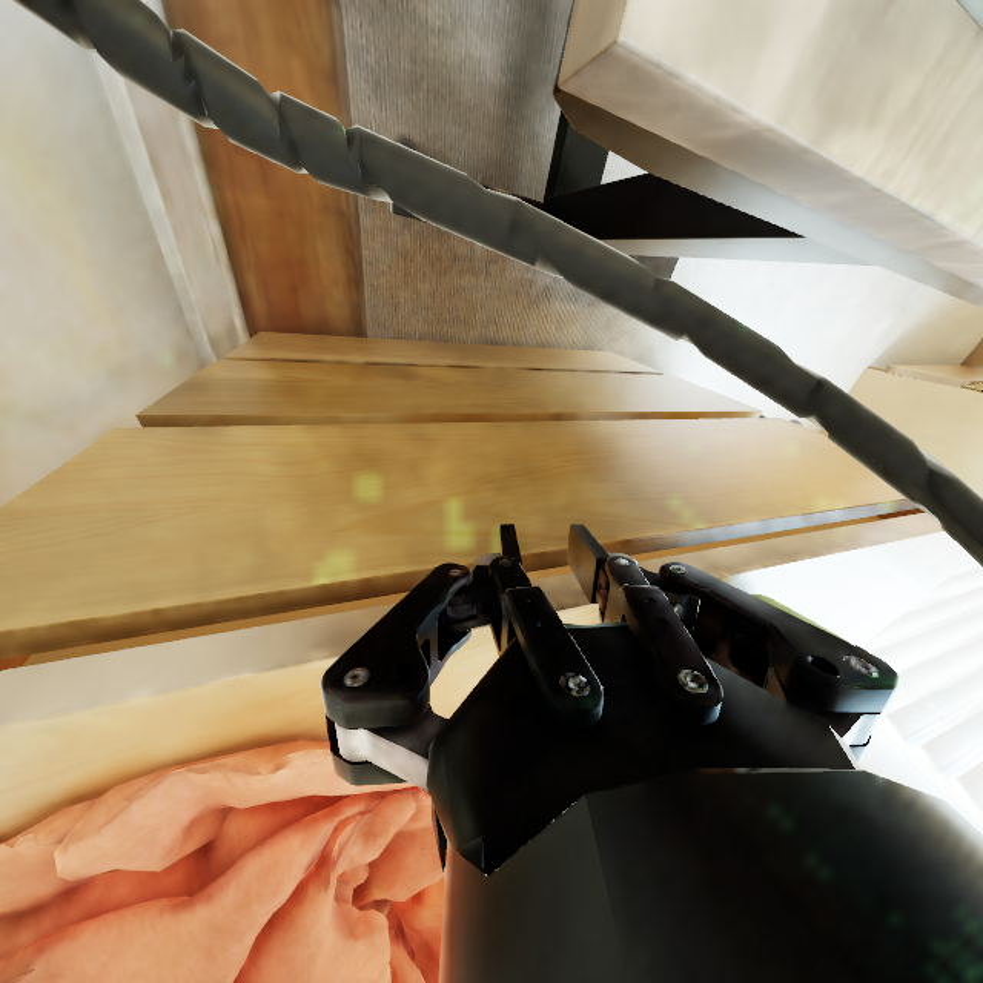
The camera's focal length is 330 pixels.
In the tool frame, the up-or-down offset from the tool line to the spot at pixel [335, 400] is 0.06 metres up.
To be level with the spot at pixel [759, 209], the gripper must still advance 0.07 metres.
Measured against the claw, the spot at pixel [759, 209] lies right.
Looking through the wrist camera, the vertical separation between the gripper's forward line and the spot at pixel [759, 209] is 0.17 metres up.
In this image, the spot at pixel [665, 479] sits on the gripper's right.
